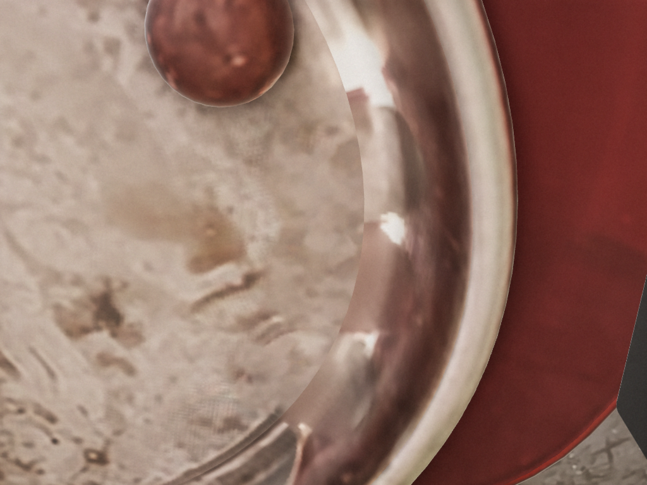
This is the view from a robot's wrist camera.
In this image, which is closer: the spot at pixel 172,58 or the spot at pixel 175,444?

spot at pixel 172,58

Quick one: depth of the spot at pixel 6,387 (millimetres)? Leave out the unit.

219

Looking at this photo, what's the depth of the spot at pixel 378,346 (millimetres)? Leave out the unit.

208

